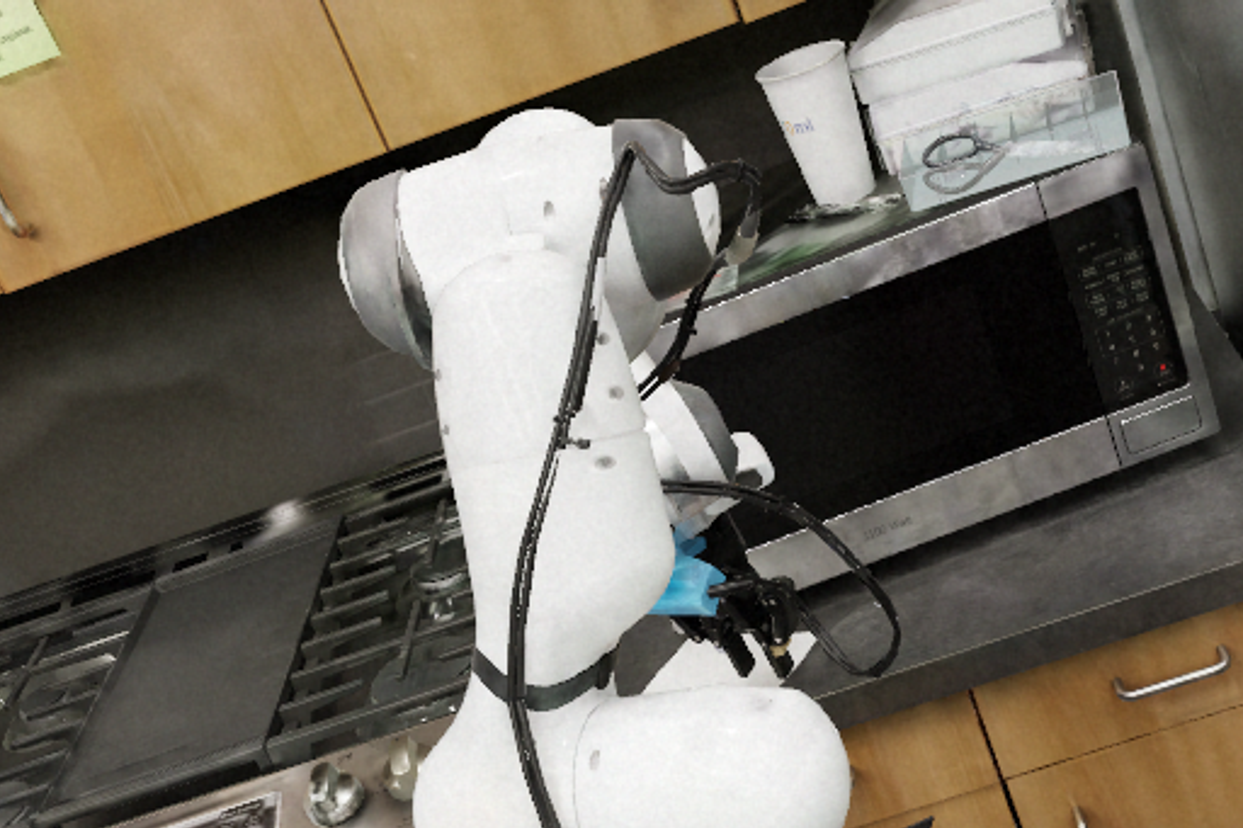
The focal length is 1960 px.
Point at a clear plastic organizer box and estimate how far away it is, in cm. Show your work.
Pixel: (1093, 117)
Opposite edges: (898, 177), (1123, 107)
Span in the image = √((1123 - 898)² + (177 - 107)²) = 236 px
Physical span ≈ 20.5 cm
Depth = focal length × physical span / span in the image = 1960 × 20.5 / 236 = 170.3 cm
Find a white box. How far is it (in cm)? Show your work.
Pixel: (1079, 64)
Opposite edges: (874, 143), (1089, 40)
Span in the image = √((1089 - 874)² + (143 - 40)²) = 238 px
Physical span ≈ 22.2 cm
Depth = focal length × physical span / span in the image = 1960 × 22.2 / 238 = 182.8 cm
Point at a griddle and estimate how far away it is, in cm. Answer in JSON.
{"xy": [224, 707], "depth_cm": 188.8}
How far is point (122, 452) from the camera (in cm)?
223.9
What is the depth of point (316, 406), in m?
2.221
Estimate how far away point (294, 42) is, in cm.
175.1
